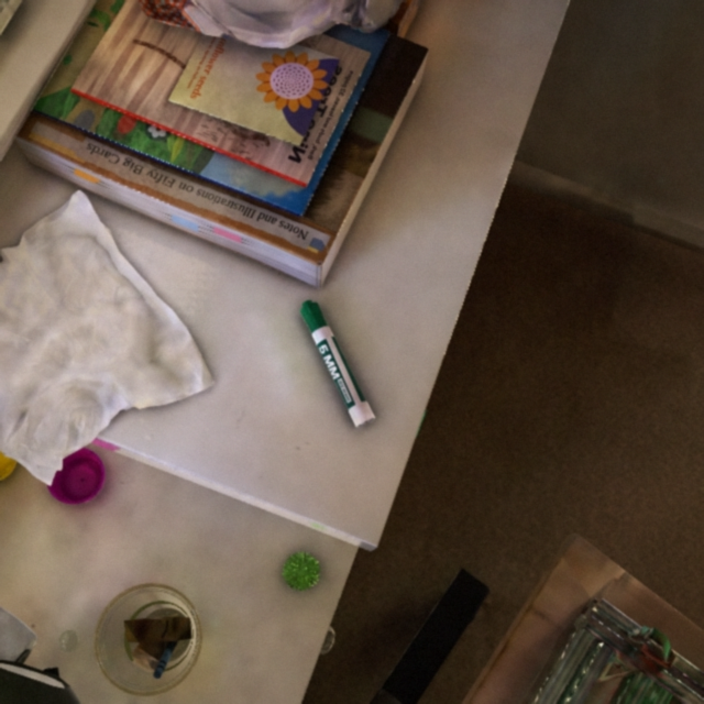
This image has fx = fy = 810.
Range to the surface at (323, 443) (cm)? Number only. 69.7
Ranking the white crumpled paper towel seen at (55, 399) and the surface at (459, 575) by distance from the camera, which comes out farther? surface at (459, 575)
Does the picture book seen at (98, 22) sit beyond the 200 centimeters mark from the camera? (yes/no) No.
am i right that the surface at (692, 514) is further from camera than the surface at (298, 684)
(yes/no) Yes.
nearer the camera? the surface at (681, 276) or the surface at (204, 263) surface at (204, 263)
how about the surface at (47, 297), is it farther than 200 centimeters from the camera
(yes/no) No.
Find the real distance, not the image one, between the white crumpled paper towel seen at (55, 399) and the picture book seen at (98, 22). Use cm. Number only. 34.5
